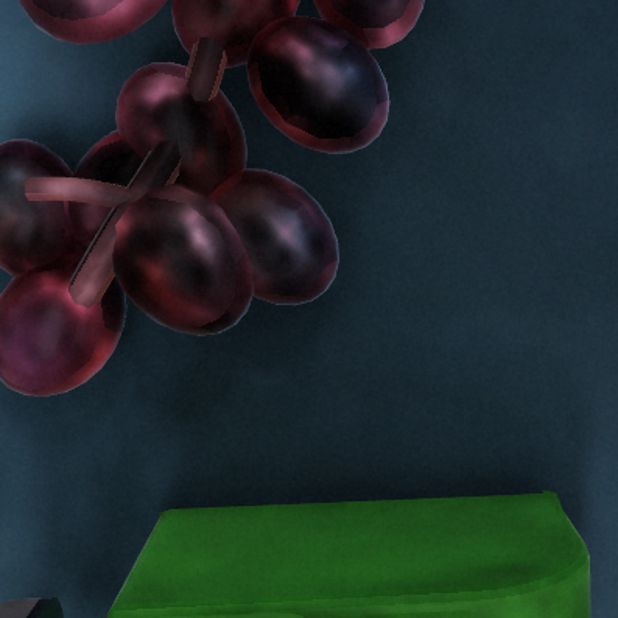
Looking through the camera, the point at <238, 544> is about six inches away.
The distance from the camera to the point at <285, 234> comes out to five inches.
From the lens, the point at <408, 24> is about five inches away.
For the point at <293, 617> versus the point at <16, 279>, closer to the camera is the point at <293, 617>.
